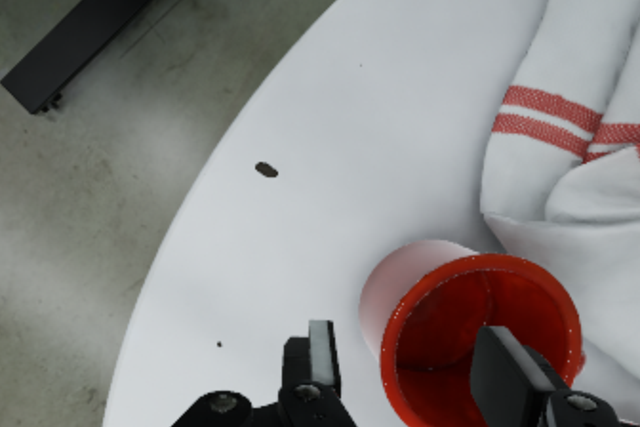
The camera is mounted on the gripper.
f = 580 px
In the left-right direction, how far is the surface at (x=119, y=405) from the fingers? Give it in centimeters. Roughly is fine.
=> left by 13 cm
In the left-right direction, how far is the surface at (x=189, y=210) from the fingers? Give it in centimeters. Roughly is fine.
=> left by 9 cm
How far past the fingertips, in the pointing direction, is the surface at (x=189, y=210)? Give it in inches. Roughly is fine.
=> around 6 in
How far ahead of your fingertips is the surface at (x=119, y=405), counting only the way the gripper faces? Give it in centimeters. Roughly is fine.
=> around 14 cm
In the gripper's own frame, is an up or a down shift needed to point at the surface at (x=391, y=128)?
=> up
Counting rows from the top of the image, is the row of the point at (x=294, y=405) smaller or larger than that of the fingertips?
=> larger
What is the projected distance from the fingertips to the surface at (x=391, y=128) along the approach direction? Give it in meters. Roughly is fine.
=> around 0.17 m
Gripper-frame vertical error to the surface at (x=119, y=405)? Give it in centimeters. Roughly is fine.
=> down by 11 cm
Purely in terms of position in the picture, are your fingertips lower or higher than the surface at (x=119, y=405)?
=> higher
